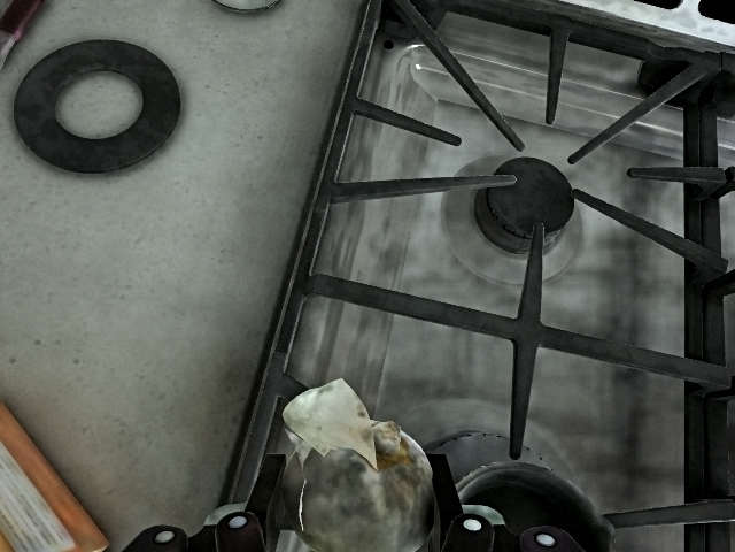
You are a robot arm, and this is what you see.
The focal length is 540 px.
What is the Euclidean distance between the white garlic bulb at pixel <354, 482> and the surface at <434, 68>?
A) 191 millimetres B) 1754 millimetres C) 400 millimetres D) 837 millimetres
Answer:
C
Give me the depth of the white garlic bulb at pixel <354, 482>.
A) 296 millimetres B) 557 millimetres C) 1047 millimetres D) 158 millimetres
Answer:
D
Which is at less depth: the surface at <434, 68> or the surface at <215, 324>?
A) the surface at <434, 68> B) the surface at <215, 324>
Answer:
B
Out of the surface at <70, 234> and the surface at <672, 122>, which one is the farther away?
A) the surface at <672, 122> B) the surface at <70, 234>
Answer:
A
